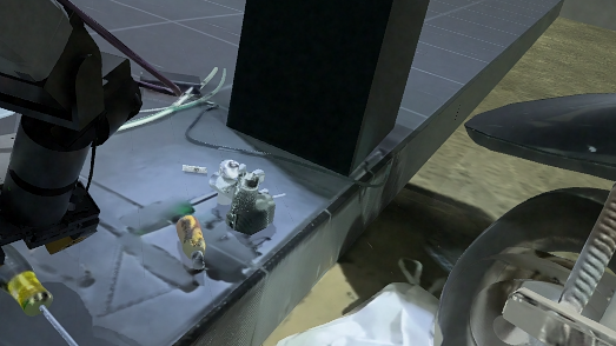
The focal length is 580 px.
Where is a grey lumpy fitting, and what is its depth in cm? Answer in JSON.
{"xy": [246, 211], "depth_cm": 76.0}
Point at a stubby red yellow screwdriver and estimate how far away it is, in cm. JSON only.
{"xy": [192, 240], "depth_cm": 68.2}
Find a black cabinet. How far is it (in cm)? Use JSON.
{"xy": [337, 71], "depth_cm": 92.8}
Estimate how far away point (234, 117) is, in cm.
105.2
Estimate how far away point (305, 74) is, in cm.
95.8
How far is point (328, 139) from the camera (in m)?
0.973
